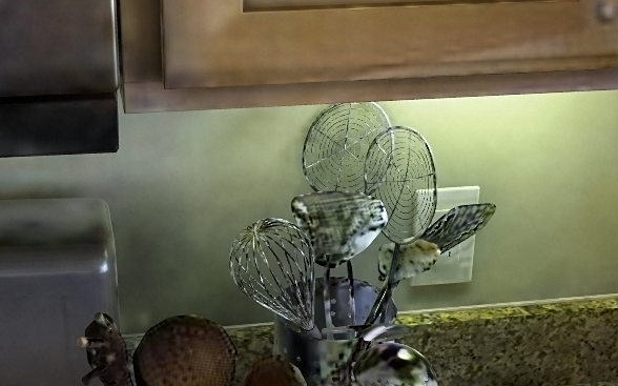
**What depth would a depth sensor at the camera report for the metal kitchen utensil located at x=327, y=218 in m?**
1.33 m

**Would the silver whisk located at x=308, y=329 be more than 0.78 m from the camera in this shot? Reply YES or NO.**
YES

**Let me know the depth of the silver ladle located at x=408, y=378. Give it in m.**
1.18 m

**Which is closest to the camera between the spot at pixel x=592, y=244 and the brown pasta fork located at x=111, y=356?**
the brown pasta fork located at x=111, y=356

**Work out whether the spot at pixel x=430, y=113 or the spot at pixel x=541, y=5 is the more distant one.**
the spot at pixel x=430, y=113

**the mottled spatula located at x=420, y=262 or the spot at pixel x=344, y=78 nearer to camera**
the spot at pixel x=344, y=78

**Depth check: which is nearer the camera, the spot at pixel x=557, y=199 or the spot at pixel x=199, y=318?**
the spot at pixel x=199, y=318

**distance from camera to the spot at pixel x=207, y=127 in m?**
1.36 m

